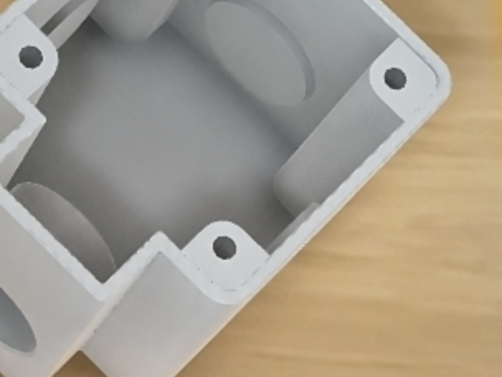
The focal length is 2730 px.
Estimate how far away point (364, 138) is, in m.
0.43
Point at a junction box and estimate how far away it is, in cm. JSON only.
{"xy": [96, 162], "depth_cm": 45.8}
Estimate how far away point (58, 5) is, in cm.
43.1
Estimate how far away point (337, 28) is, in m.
0.43
